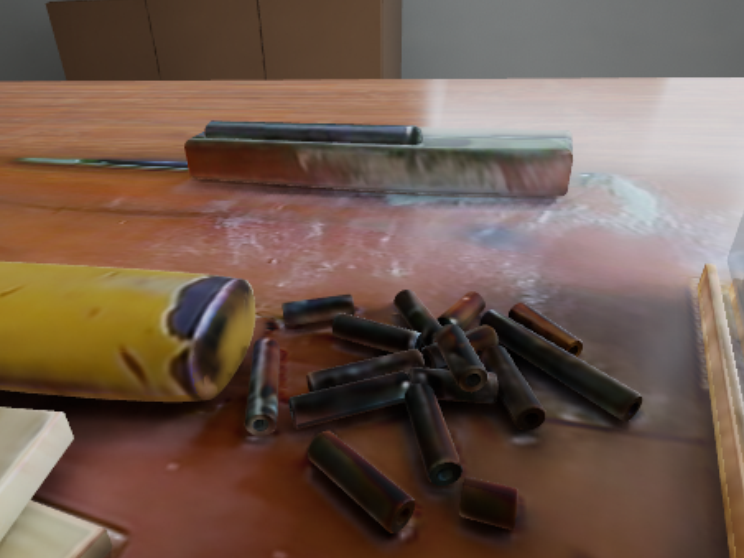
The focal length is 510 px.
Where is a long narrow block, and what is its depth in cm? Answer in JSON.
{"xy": [381, 167], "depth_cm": 17.2}
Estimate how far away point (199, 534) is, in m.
0.066
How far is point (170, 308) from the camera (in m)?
0.083
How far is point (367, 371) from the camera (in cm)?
8.6
